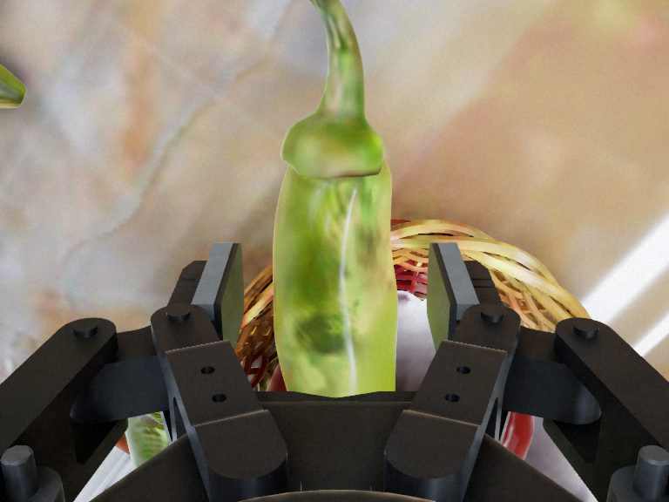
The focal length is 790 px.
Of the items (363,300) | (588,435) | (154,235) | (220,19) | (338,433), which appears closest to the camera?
(338,433)

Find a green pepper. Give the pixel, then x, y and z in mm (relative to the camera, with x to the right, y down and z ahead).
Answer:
(326, 342), at (-2, 27, 232)

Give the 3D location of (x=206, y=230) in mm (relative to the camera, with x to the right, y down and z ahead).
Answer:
(-48, -8, 297)

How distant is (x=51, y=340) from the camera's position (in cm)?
16.0

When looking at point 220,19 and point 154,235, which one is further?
point 154,235

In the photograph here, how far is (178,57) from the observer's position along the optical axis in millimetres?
270

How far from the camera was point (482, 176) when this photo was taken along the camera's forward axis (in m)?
0.288

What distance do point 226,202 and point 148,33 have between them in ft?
0.213

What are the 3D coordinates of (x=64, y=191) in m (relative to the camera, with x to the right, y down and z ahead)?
(-0.099, -0.022, 0.291)

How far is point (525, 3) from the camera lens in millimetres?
263

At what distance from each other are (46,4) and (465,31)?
140 millimetres

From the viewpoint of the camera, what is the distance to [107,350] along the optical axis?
0.160 metres

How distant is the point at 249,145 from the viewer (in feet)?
0.930

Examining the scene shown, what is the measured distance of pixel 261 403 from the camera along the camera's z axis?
143 millimetres

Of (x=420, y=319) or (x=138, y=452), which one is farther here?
(x=420, y=319)

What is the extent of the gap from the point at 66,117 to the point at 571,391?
199 mm

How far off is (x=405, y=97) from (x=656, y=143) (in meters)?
0.092

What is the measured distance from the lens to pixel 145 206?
29.3 centimetres
